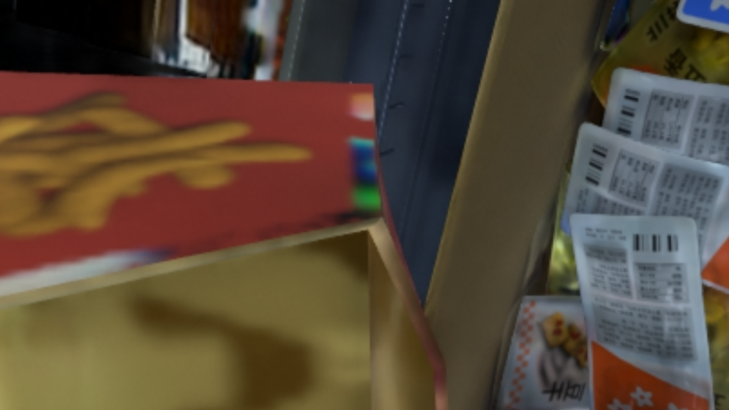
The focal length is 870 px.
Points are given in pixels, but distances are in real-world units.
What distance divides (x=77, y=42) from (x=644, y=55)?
1.222 ft

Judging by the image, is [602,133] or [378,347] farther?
[602,133]

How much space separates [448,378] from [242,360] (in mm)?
230

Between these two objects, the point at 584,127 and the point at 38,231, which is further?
the point at 584,127

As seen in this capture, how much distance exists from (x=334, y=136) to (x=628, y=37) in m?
0.34

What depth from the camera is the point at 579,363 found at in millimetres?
455

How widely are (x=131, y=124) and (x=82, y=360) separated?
2.01 inches

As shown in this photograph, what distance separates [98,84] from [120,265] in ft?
0.17

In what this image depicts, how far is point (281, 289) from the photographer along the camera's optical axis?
0.14 meters

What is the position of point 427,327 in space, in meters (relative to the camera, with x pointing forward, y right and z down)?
(0.095, 0.007, 0.013)

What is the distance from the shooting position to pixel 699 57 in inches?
15.03

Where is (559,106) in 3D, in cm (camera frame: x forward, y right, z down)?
(38.4, 8.7, -4.4)

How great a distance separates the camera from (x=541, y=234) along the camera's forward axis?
1.448ft

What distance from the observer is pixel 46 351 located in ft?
0.46

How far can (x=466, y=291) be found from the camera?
0.35 m

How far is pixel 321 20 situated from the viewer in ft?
1.61

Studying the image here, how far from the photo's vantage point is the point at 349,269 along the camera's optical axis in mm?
141

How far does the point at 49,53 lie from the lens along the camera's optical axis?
1.848 ft

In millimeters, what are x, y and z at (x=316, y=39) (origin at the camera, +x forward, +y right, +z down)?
(491, -27, -93)

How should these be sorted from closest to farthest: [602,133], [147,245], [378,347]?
[147,245] < [378,347] < [602,133]

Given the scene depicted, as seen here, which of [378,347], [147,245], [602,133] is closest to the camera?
[147,245]

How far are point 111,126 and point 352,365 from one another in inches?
2.44

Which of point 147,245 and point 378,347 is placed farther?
point 378,347
